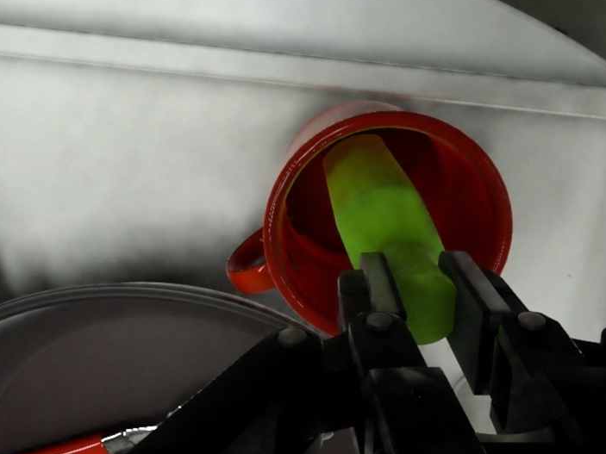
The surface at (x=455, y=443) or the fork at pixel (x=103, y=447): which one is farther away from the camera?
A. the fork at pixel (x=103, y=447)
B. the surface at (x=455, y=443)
A. the fork at pixel (x=103, y=447)
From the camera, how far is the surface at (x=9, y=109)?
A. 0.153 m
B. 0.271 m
B. 0.271 m
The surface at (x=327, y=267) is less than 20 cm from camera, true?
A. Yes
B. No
B. No
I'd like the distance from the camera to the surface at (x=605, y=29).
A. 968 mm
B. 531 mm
A. 968 mm
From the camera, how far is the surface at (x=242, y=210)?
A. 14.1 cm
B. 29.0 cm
B. 29.0 cm
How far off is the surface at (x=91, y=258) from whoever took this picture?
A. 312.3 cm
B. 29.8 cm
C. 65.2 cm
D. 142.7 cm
B. 29.8 cm
